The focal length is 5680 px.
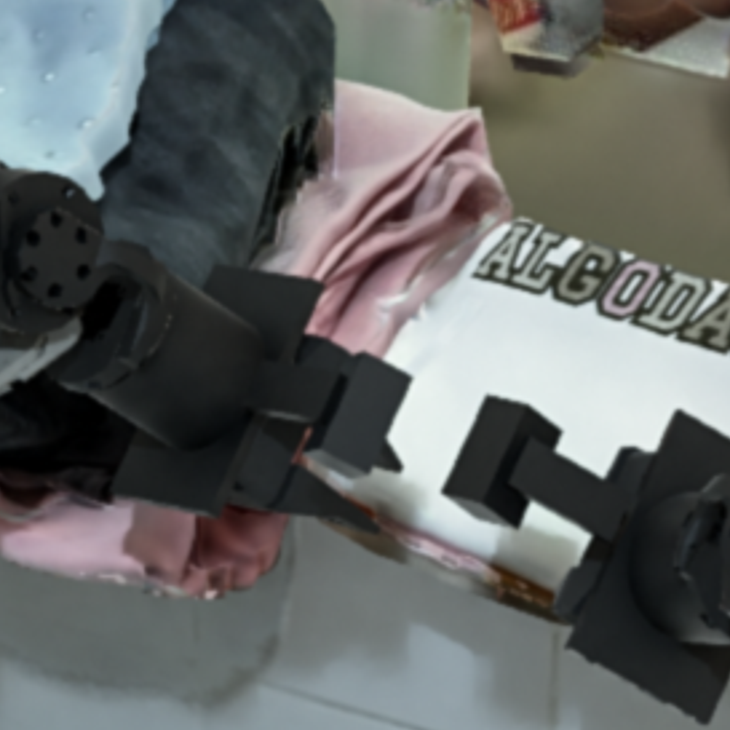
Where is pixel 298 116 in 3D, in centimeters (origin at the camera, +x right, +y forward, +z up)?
(-2.9, 242.7, 10.6)

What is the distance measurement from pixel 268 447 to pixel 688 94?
106.0 centimetres

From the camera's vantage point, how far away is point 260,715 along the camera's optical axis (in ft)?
8.232

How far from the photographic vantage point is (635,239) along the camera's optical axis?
313.8cm

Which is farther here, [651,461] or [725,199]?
[725,199]

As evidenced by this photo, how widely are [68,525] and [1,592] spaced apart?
0.168 metres

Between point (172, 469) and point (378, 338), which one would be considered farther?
point (378, 338)

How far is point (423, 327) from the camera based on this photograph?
7.810 feet

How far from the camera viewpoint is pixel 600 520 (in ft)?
6.995

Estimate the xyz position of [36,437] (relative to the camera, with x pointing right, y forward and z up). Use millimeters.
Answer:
(-134, 2315, -29)

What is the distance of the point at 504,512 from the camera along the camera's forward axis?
2.125 metres

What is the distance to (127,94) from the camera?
2330 millimetres

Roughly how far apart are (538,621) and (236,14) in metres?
0.286

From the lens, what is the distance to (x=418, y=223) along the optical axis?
2.455m

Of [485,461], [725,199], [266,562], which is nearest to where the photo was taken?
[485,461]

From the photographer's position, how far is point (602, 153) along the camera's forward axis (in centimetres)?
319.3

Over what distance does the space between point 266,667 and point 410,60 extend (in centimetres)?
61.1
